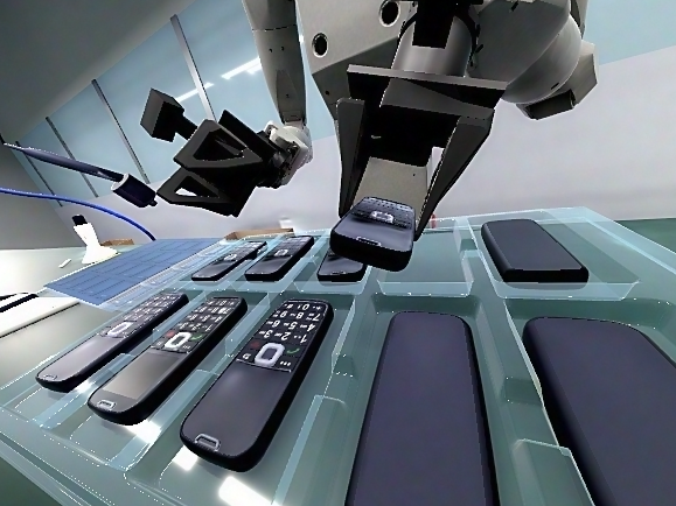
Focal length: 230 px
Using depth, how far is the black keypad phone at pixel 210,324 from pixel 542,105?
(A) 66 centimetres
(B) 297 centimetres
(C) 31 centimetres
(D) 140 centimetres
(A)
Along the viewing direction, how far away is the black keypad phone at pixel 210,324?
(A) 20 centimetres
(B) 14 centimetres
(A)
How far back from the lens is pixel 542,105?
(A) 12 centimetres
(B) 45 centimetres
(C) 23 centimetres
(B)
Pixel 223,181 is further than pixel 147,405 by how much?
(A) 13 centimetres
(B) 8 centimetres
(C) 6 centimetres
(D) 4 centimetres
(A)
Length of the straight line joining pixel 167,302 and pixel 374,120?
(A) 7 centimetres
(B) 14 centimetres
(C) 58 centimetres
(D) 29 centimetres
(D)
What distance is there between pixel 559,15 and pixel 147,405?
(A) 79 centimetres
(B) 48 centimetres
(C) 17 centimetres
(D) 28 centimetres
(B)
